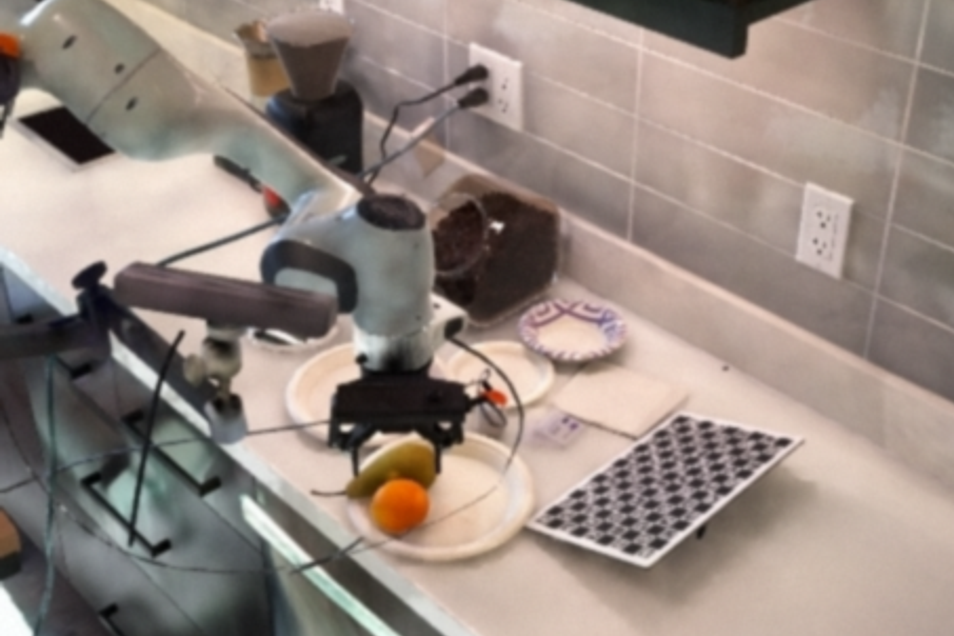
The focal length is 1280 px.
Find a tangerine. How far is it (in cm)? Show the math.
Location: (392, 514)
Endpoints: (370, 506), (429, 506)
Size in the image = 429 − 370 = 59 px
True size ≈ 6.7 cm
Depth = focal length × true size ÷ size in the image = 1280 × 6.7 ÷ 59 = 145.4 cm
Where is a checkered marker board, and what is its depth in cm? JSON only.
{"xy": [626, 510], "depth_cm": 147.6}
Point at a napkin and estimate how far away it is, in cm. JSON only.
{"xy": [630, 396], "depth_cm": 171.7}
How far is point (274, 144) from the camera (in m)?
1.376
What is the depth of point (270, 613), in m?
1.777
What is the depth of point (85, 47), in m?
1.236
